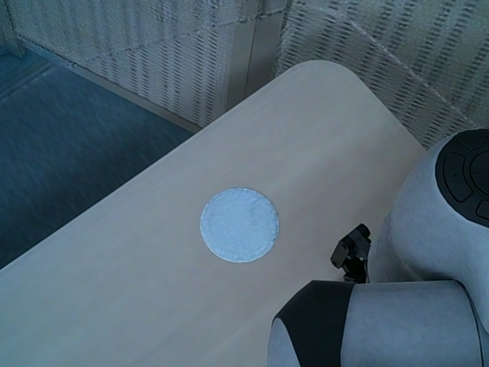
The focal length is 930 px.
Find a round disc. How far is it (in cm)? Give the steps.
Location: (247, 224)
Edges: (212, 197), (266, 252)
Span in pixels = √((266 - 212)² + (252 - 197)²) = 77 px
Physical span ≈ 7.6 cm
Distance = focal length · physical span / span in pixels = 930 · 7.6 / 77 = 91.8 cm
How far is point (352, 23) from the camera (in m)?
1.18
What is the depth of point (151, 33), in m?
1.46
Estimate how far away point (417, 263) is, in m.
0.57
